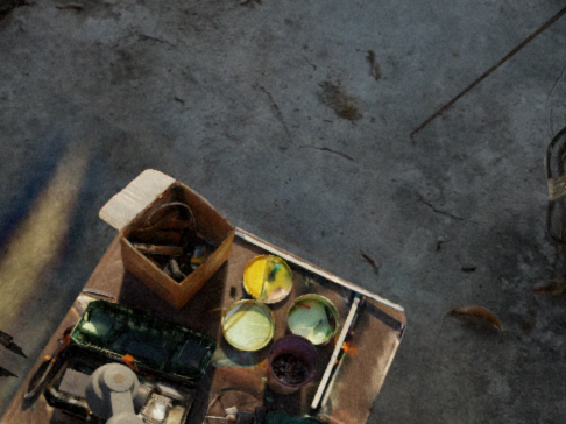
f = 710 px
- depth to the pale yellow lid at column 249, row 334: 5.7 feet
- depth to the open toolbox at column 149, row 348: 5.3 feet
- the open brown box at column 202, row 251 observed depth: 5.8 feet
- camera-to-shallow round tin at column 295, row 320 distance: 5.8 feet
